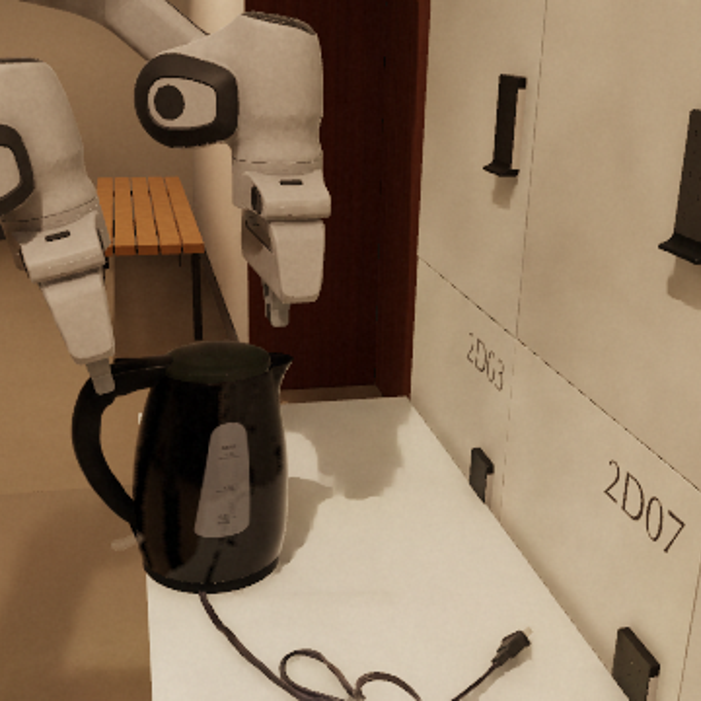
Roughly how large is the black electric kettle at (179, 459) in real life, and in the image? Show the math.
Real size ≈ 23.1 cm
Edge pixels: (175, 580), (184, 345)
Apparent size = √((184 − 175)² + (580 − 345)²) = 235 px
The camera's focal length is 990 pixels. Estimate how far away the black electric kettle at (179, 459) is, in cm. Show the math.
Distance from the camera = focal length × real size ÷ apparent size = 990 × 23.1 ÷ 235 = 97.3 cm
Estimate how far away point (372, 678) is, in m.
0.79
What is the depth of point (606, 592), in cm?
89.2
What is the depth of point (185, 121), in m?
0.91
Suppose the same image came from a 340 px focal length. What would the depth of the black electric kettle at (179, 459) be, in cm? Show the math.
Distance from the camera = focal length × real size ÷ apparent size = 340 × 23.1 ÷ 235 = 33.4 cm
